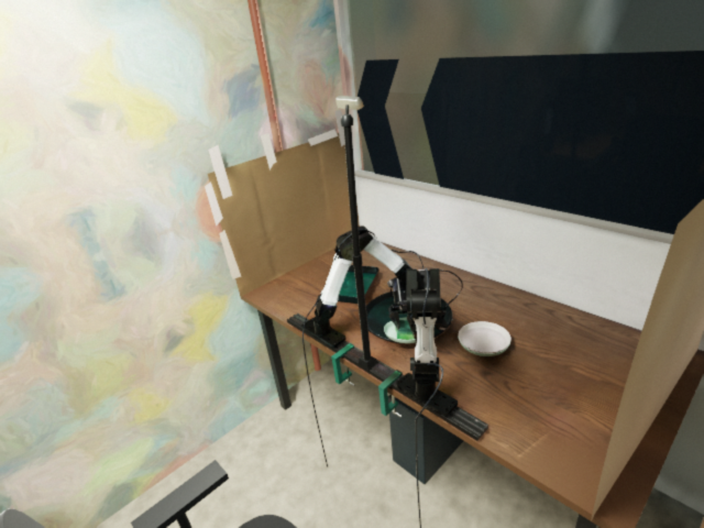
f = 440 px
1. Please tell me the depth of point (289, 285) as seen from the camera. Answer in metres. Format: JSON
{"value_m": 2.12}
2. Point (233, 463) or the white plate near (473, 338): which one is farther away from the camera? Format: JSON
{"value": "point (233, 463)"}
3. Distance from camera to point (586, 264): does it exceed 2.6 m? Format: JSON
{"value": false}
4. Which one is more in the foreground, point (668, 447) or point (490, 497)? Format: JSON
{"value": "point (668, 447)"}
